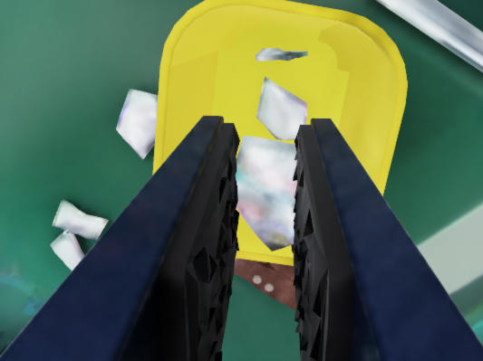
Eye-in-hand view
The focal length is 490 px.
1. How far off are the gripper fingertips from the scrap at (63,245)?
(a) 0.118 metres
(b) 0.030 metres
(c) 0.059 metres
(a) 0.118 metres
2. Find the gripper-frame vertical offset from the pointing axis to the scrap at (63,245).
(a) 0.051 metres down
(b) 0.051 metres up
(a) 0.051 metres down
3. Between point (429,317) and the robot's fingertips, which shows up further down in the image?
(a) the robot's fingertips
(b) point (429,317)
(b) point (429,317)
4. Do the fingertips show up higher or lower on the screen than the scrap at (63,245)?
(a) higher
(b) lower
(a) higher
